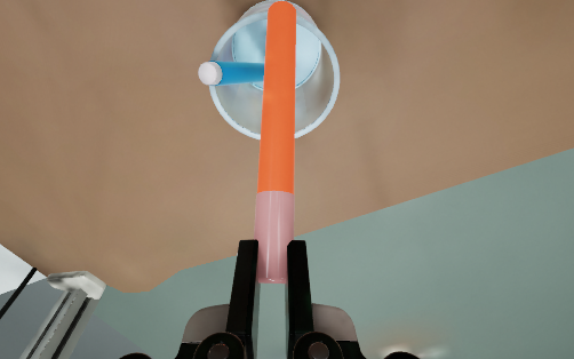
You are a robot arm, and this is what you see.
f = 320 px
The blue felt pen at (212,76) sits 18.6 centimeters from the camera.
The z-distance from the camera to pixel (455,197) is 134.1 centimeters.
The distance separating pixel (365,236) and the blue felt pen at (212,76) is roughly 138.0 centimeters.
Seen from the camera, the orange felt pen at (271,252) lies at a depth of 11.1 centimeters.
Pixel (404,26) lies at roughly 28.2 centimeters from the camera.
From the lens, pixel (358,248) is about 151.6 centimeters away.
